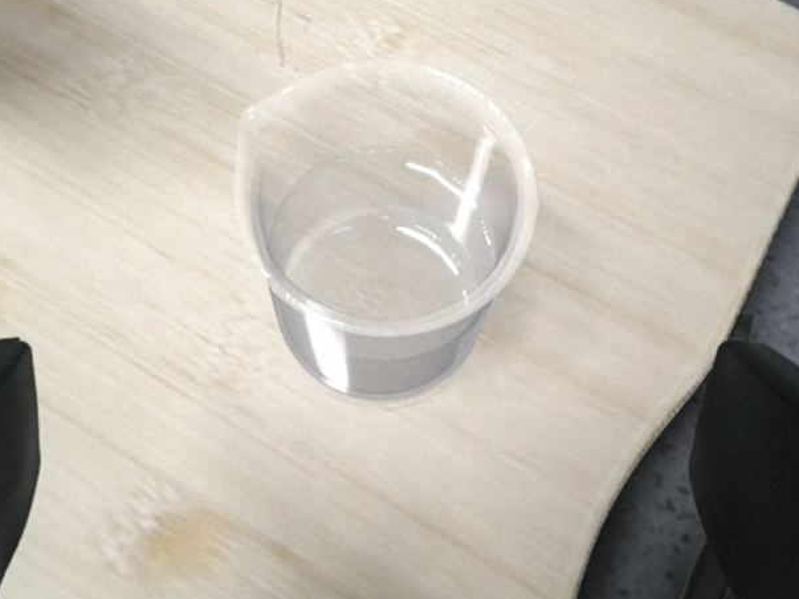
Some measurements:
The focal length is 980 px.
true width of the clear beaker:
0.047 m
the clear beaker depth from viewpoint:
0.186 m
